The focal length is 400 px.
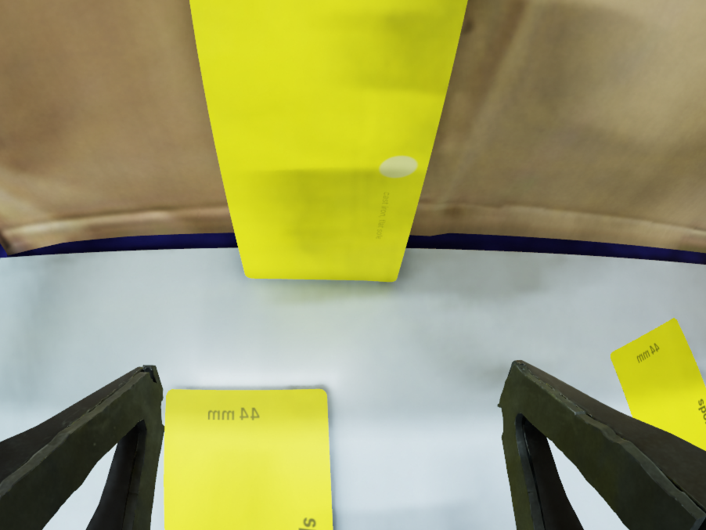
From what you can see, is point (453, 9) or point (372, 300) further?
point (372, 300)

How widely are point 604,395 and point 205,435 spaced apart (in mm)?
205

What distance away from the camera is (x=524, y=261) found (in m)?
0.216

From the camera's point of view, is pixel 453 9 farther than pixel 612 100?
No

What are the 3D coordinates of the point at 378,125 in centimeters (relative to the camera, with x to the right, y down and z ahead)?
(0.9, -4.6, 12.8)

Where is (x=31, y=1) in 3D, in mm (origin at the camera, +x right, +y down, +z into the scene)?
(-104, -91, 84)

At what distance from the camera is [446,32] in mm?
100

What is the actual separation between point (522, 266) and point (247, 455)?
6.81 inches

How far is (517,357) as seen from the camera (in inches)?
7.43

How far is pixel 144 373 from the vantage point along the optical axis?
0.280ft

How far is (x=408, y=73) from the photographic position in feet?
0.368

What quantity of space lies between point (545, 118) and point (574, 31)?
4.6 cm

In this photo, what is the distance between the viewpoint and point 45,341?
0.558ft

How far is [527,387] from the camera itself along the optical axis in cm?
8.2

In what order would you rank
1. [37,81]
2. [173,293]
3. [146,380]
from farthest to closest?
[173,293]
[37,81]
[146,380]

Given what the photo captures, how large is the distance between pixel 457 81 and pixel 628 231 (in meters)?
0.179

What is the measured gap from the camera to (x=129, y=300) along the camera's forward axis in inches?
7.33
